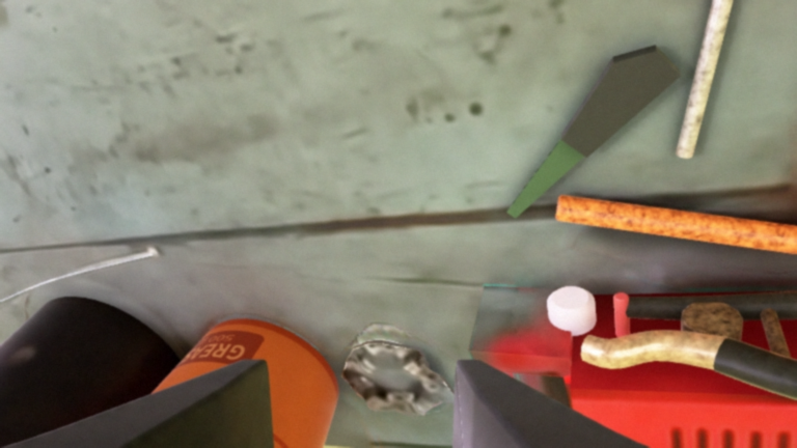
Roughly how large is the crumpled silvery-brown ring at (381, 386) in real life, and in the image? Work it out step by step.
Actual span ≈ 6.5 cm
Edges: (343, 370), (450, 385)
Span in the image = √((450 - 343)² + (385 - 370)²) = 108 px
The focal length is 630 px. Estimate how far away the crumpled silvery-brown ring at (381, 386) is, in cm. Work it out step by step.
Distance from the camera = focal length · actual span / span in the image = 630 · 6.5 / 108 = 37.9 cm
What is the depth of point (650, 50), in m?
0.227
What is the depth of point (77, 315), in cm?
39.5
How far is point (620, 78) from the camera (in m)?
0.233
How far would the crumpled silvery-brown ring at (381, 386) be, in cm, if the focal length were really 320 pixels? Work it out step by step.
Distance from the camera = focal length · actual span / span in the image = 320 · 6.5 / 108 = 19.3 cm
